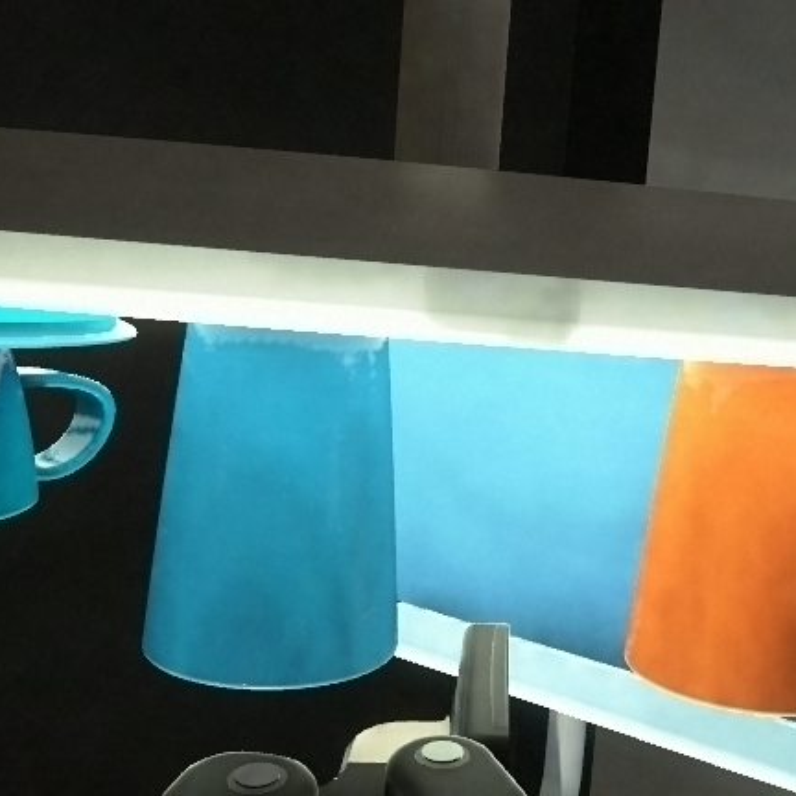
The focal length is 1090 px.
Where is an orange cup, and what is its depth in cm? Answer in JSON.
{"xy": [750, 492], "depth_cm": 16.4}
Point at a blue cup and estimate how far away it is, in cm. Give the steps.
Pixel: (242, 494)
Endpoints: (162, 501), (394, 519)
Apparent span = sqrt((394 - 162)^2 + (519 - 501)^2) = 233 px
Real span: about 3.5 cm
Distance from the camera = focal length * real span / apparent span = 1090 * 3.5 / 233 = 16.4 cm
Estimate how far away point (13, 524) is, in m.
1.178
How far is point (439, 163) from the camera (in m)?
0.550
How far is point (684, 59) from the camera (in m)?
1.471
